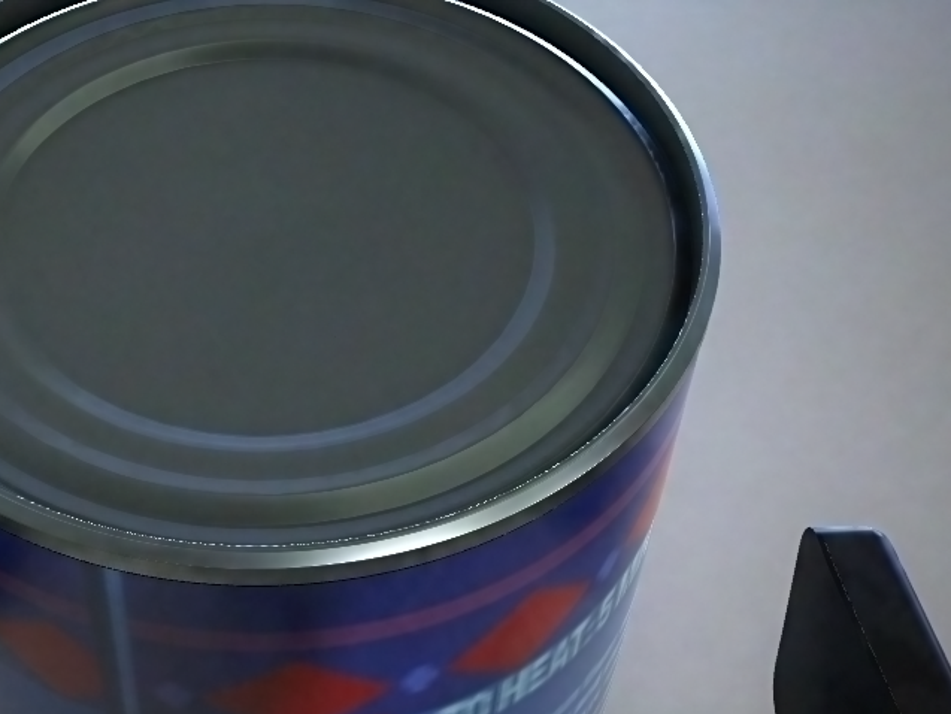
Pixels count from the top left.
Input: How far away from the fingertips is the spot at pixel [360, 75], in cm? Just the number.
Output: 4.3
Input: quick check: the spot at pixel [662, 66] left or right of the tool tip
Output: right
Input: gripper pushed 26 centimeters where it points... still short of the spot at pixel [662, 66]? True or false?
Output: False
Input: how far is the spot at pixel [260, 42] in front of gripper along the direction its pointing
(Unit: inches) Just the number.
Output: 0.6
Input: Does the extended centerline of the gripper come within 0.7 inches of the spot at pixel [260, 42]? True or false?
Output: False
